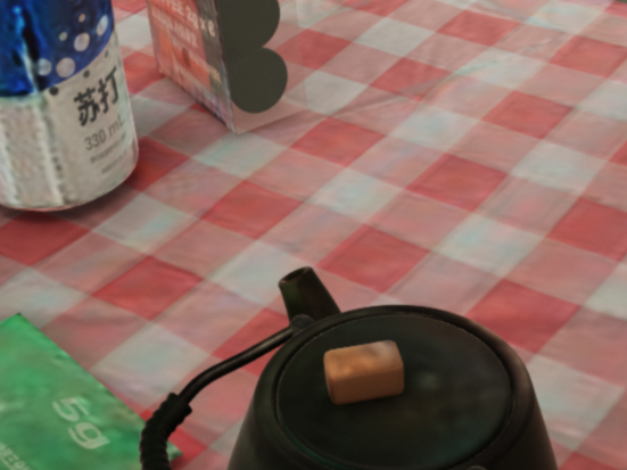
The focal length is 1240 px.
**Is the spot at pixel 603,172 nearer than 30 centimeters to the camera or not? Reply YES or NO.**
NO

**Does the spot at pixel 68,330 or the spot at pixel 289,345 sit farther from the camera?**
the spot at pixel 68,330

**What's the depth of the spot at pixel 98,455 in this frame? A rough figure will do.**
38 centimeters

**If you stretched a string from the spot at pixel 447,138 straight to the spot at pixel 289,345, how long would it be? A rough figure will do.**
22 centimeters

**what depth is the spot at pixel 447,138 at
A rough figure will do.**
52 centimeters

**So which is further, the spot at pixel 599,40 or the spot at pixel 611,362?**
the spot at pixel 599,40

